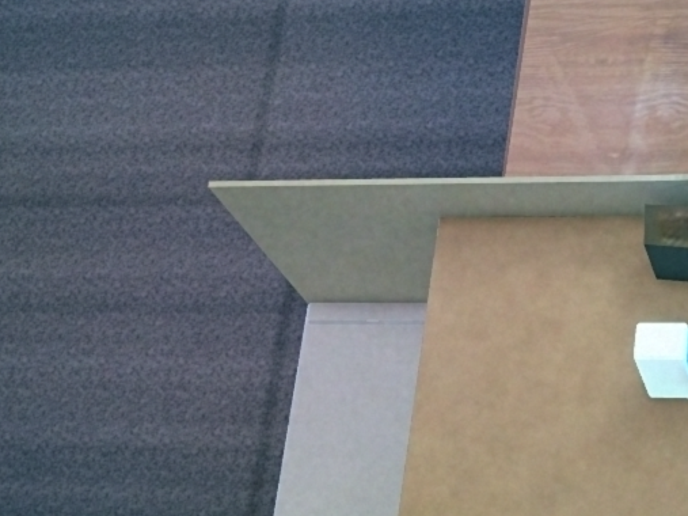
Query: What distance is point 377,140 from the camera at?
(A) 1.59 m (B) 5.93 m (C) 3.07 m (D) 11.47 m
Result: C
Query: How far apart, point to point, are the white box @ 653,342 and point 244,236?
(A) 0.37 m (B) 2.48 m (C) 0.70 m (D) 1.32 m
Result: D
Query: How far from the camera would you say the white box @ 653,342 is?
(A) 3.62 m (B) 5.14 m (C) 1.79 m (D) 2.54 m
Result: C
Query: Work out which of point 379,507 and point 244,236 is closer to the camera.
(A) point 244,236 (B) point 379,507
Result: B
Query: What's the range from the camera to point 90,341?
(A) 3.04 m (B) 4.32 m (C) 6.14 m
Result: A
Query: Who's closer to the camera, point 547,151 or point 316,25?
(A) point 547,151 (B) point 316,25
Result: A
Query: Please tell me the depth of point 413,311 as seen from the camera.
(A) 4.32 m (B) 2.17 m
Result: B
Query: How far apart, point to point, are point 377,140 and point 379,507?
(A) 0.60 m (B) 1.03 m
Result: B
